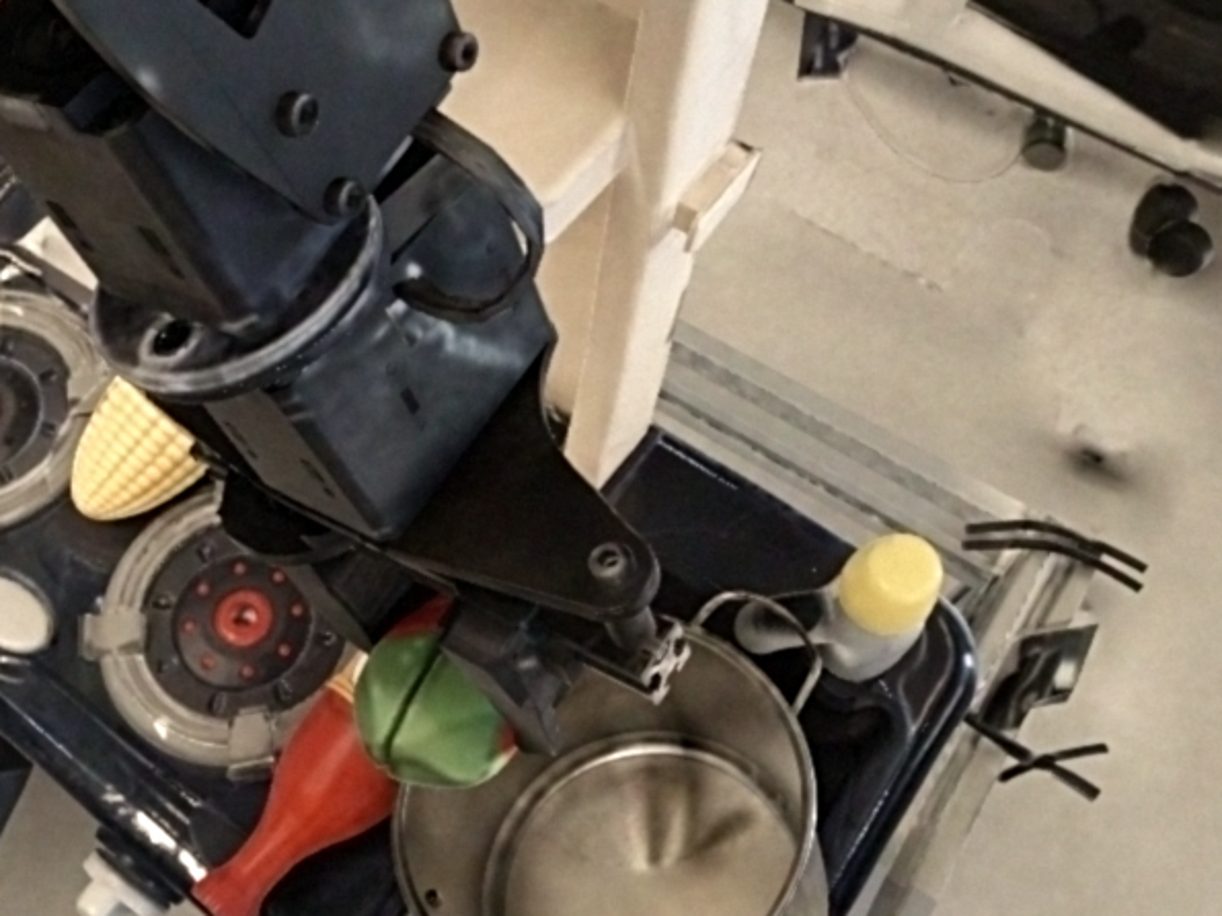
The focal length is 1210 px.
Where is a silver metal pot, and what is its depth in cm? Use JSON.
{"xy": [689, 820], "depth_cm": 32.8}
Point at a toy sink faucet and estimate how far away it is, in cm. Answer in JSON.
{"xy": [886, 594], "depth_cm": 29.3}
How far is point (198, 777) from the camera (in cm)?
32.4
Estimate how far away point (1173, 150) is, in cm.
100.4
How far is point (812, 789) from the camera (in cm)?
25.6
